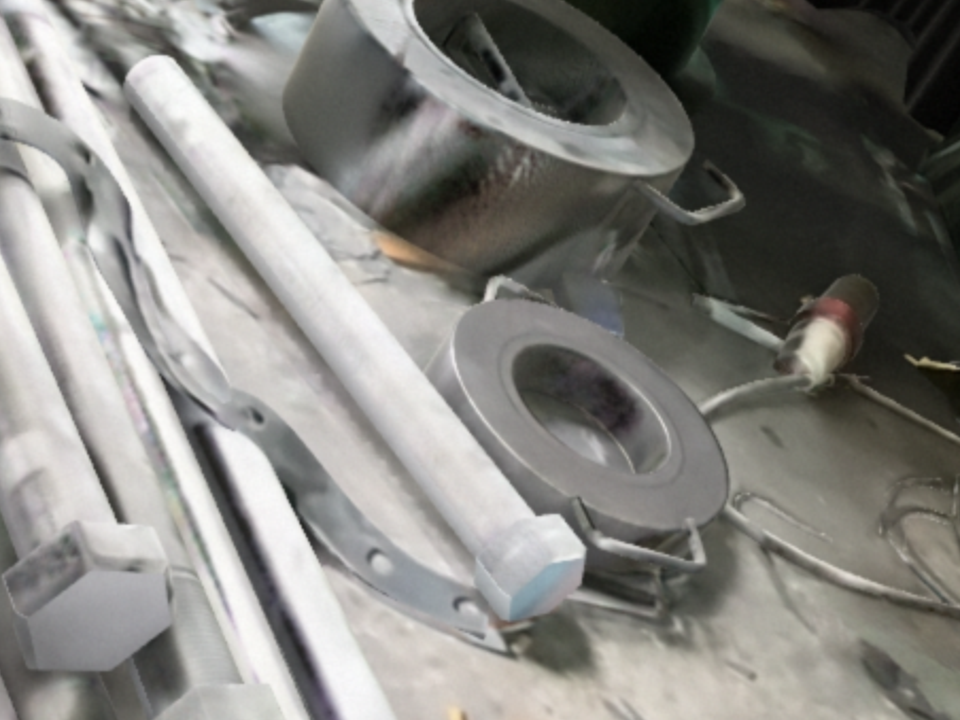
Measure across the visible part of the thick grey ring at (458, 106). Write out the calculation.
Real size ≈ 42.5 cm
Edge pixels: (308, 31), (694, 224)
Size in the image = sqrt((694 - 308)^2 + (224 - 31)^2) = 432 px
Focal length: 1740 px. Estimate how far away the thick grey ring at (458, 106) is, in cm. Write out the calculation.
Distance = focal length * real size / size in the image = 1740 * 42.5 / 432 = 171.2 cm
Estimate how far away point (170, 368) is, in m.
1.267
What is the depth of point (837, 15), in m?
2.872
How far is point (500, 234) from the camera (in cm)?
166.7
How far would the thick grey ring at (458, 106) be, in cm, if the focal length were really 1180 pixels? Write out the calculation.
Distance = focal length * real size / size in the image = 1180 * 42.5 / 432 = 116.1 cm
